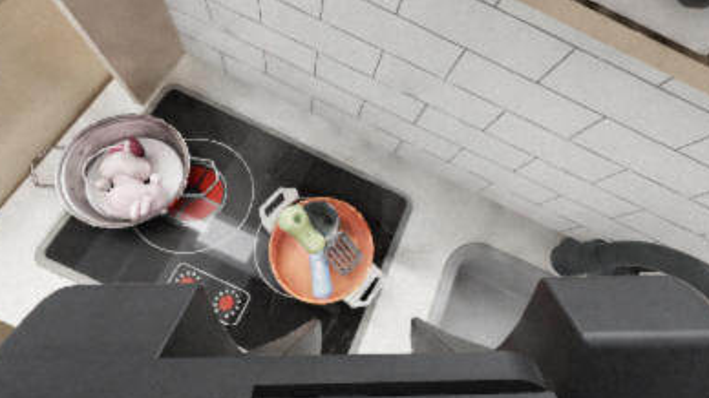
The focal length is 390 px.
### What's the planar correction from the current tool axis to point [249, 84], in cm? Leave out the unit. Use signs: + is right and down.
(-11.4, -1.5)

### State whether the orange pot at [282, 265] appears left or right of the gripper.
left

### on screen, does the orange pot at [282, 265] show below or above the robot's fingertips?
above

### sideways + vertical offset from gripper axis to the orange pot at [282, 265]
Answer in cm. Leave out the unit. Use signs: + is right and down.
(-7.0, 10.6)

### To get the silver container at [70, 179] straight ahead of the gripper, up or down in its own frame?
down

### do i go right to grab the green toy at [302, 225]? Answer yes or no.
no

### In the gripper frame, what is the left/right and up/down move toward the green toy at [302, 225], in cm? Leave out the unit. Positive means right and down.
(-4.6, 5.3)

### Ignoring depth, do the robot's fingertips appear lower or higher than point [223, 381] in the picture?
higher

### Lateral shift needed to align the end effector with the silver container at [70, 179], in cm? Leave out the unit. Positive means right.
-23.5

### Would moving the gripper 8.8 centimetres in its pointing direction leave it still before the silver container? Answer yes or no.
yes

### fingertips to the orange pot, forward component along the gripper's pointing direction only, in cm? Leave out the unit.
14.9

